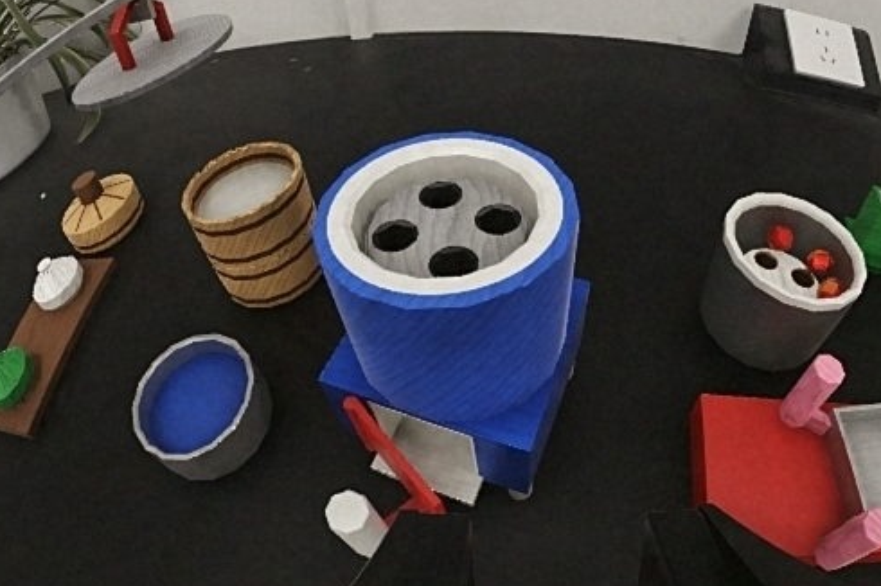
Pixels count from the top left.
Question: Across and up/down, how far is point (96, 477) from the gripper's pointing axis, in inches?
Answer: 9.8 to the left, 2.7 down

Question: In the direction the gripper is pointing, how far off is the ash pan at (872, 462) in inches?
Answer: 4.7

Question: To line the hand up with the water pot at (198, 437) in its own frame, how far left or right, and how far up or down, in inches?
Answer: 6.6 to the left, 1.5 down

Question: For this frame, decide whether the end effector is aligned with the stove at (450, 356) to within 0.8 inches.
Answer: no

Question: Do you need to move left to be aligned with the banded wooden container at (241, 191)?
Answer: yes

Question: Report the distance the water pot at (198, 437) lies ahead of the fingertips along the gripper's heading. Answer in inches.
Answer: 5.2

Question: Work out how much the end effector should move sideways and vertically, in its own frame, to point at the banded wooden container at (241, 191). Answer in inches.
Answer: 6.6 to the left, 3.3 up

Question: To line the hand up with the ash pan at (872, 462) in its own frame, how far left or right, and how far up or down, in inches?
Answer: 6.5 to the right, 1.9 down

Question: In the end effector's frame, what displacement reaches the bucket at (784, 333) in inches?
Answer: 5.0 to the right, 0.3 up, 6.5 forward

